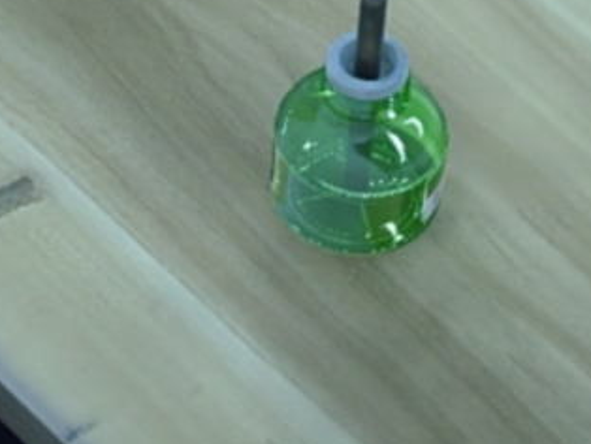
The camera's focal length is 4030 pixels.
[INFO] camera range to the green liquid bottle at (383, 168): 103 centimetres.
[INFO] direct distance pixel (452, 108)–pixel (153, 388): 13 centimetres.
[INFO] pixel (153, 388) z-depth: 102 centimetres.
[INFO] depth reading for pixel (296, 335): 103 centimetres.
